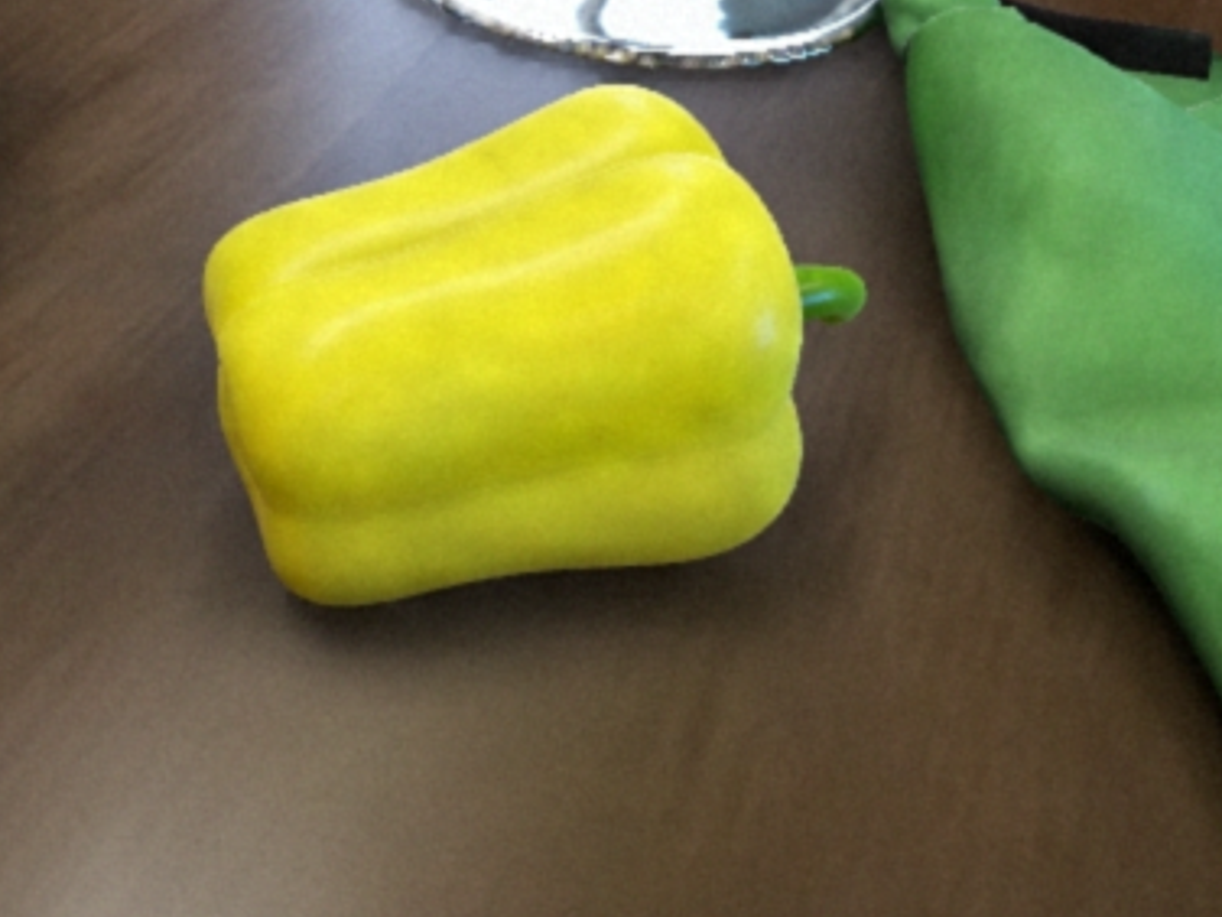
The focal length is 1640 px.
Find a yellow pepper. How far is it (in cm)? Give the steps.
Pixel: (469, 430)
Edges: (237, 467), (806, 266)
Apparent size = sqrt((806 - 237)^2 + (467 - 266)^2) = 603 px
Real size ≈ 5.7 cm
Distance from the camera = focal length * real size / apparent size = 1640 * 5.7 / 603 = 15.5 cm
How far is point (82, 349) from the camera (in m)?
0.202
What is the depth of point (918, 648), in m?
0.174
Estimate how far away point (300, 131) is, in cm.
24.6
